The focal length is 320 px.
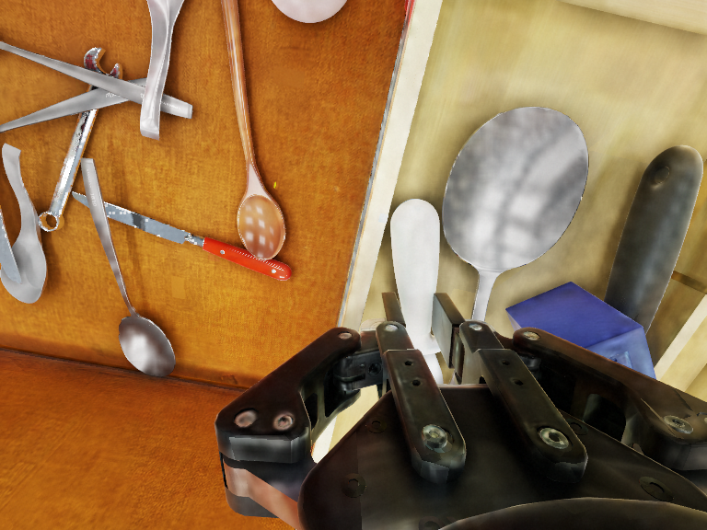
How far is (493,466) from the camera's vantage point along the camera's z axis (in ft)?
0.23

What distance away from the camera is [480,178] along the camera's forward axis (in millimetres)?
151

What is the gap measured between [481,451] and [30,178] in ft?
1.34

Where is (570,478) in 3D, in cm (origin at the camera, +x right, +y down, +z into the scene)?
(4.4, 4.3, 6.3)

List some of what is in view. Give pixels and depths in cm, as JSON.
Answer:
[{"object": "silver utensil", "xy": [157, 351], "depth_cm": 35.5}, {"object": "large silver steel spoon", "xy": [507, 198], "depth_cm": 15.7}, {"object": "silver wrench", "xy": [79, 147], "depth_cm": 27.2}, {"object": "wooden spoon", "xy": [254, 218], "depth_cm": 28.7}]

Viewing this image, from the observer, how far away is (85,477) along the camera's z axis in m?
0.26

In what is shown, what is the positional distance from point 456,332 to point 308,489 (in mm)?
86

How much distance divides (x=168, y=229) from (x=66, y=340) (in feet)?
0.67

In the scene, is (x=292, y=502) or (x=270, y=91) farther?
(x=270, y=91)

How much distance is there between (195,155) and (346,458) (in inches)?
11.15

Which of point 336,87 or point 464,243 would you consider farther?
point 336,87

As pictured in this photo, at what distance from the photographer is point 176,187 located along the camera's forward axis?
28.6 cm

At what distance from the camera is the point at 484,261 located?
0.530 feet

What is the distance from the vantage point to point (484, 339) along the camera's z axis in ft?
0.37

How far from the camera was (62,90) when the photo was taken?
263mm

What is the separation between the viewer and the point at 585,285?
6.79 inches

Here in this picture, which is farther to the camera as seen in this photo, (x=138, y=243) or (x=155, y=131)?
(x=138, y=243)

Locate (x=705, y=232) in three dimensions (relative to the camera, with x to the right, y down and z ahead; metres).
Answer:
(0.156, -0.014, 0.140)
